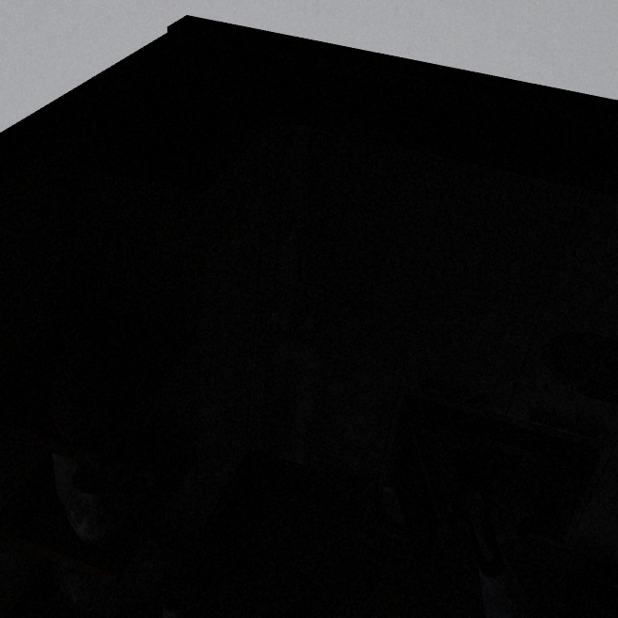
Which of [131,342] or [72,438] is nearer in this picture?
[72,438]

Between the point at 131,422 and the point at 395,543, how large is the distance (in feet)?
5.203

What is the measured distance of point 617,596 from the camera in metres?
2.646

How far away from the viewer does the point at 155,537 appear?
2.269 metres

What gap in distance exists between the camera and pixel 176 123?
6.369 ft

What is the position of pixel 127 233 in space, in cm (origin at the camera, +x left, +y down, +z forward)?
(39.0, -16.1, 178.5)

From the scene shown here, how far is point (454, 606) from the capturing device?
2815 millimetres

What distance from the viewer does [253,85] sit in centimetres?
217.9

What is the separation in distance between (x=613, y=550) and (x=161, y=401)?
1.378m

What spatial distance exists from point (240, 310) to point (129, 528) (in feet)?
2.041

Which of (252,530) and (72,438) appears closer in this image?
(72,438)

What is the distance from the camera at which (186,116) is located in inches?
78.00

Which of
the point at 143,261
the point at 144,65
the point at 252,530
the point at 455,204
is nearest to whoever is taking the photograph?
the point at 143,261

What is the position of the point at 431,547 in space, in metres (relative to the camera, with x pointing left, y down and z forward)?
(-0.322, 0.628, 2.153)

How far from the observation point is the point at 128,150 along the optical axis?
1.807 meters

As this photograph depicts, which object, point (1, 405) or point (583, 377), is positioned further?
point (1, 405)

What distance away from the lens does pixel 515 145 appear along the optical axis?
202.1 centimetres

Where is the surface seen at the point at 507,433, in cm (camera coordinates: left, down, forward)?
(-57.1, 35.8, 239.2)

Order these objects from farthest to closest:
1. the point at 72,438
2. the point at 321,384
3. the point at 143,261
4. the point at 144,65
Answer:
the point at 321,384
the point at 144,65
the point at 143,261
the point at 72,438

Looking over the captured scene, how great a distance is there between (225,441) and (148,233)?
79.4 cm

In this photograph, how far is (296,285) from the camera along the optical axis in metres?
2.247

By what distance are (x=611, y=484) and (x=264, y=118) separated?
134.1cm

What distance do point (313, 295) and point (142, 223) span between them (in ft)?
2.057
